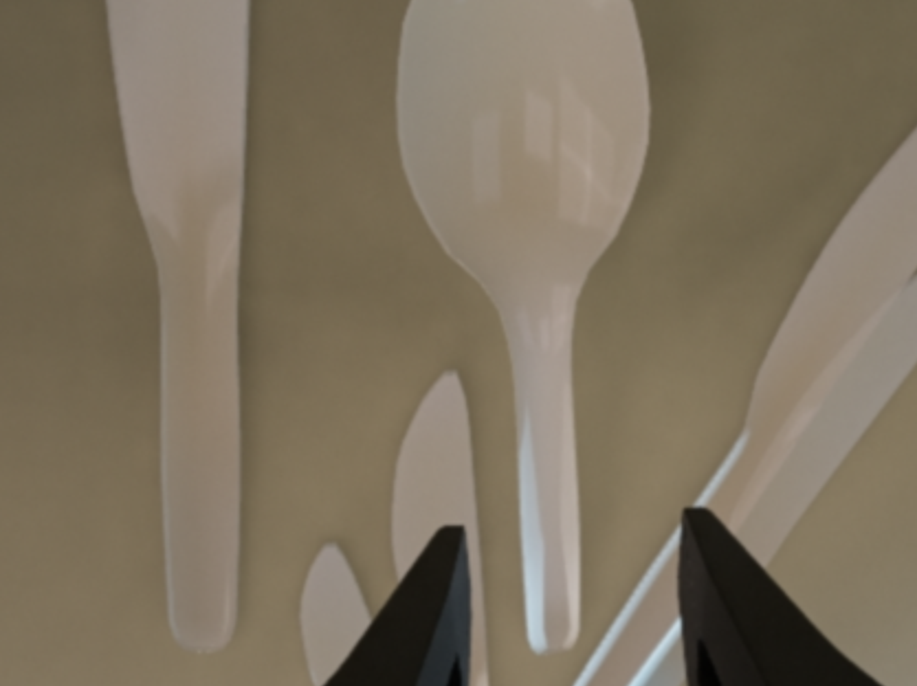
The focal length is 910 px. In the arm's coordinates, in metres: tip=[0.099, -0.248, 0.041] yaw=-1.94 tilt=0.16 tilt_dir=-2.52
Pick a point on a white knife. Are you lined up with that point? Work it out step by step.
White knife: pixel (192, 58)
Where the gripper would land: (541, 402)
Offset right in the image ~ -0.040 m
Offset up in the image ~ 0.052 m
Image right, in the arm's axes = (cos(yaw), sin(yaw)) = (cos(-1.94), sin(-1.94)) = (-0.361, -0.933)
Image up, in the arm's axes = (-sin(yaw), cos(yaw)) = (0.933, -0.361)
Move = offset right * image right + offset up * image up = -0.040 * (-0.361, -0.933) + 0.052 * (0.933, -0.361) = (0.063, 0.019) m
Goal = tip + move = (0.099, -0.248) + (0.063, 0.019) = (0.162, -0.229) m
Distance to move = sqrt(0.063**2 + 0.019**2) = 0.066 m
Lined up (within 0.02 m)? 0.066 >= 0.02, so no
